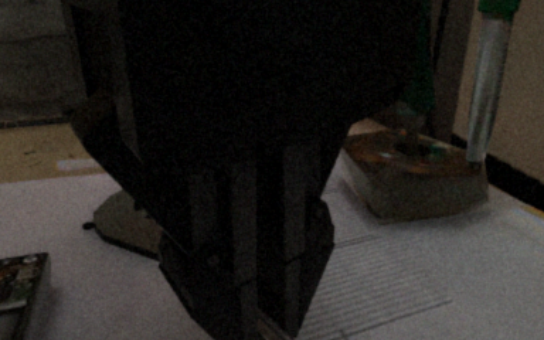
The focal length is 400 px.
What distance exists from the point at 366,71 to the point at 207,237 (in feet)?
0.20

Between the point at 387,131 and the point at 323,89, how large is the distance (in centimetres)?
25.0

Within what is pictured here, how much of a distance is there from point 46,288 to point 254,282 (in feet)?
0.40

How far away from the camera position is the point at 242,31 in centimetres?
7.7

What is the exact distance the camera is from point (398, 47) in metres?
0.11

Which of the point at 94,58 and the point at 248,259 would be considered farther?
the point at 248,259

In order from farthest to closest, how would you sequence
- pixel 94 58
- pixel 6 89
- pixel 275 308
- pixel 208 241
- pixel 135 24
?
pixel 6 89 → pixel 275 308 → pixel 208 241 → pixel 94 58 → pixel 135 24

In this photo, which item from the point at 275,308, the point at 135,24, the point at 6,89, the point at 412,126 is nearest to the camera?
the point at 135,24

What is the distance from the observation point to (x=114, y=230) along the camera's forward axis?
9.87 inches

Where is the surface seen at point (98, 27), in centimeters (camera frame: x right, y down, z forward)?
(-3.8, -3.1, 8.3)

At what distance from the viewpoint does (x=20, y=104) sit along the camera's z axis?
1.377 ft

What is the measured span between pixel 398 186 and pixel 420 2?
0.17 m

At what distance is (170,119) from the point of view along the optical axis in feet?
0.25

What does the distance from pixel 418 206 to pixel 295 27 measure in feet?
0.71

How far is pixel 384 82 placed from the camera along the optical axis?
4.27 inches

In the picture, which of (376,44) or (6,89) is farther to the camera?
(6,89)

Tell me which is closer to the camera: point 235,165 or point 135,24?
point 135,24

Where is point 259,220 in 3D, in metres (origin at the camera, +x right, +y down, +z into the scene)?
(-0.004, 0.017, 0.140)

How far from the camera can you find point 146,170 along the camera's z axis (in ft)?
0.32

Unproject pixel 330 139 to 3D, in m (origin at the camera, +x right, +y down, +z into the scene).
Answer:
(0.019, -0.010, 0.133)

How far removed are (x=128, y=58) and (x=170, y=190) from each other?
0.150 ft

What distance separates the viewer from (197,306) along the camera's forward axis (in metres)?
0.12

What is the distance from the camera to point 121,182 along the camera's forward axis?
0.09 m
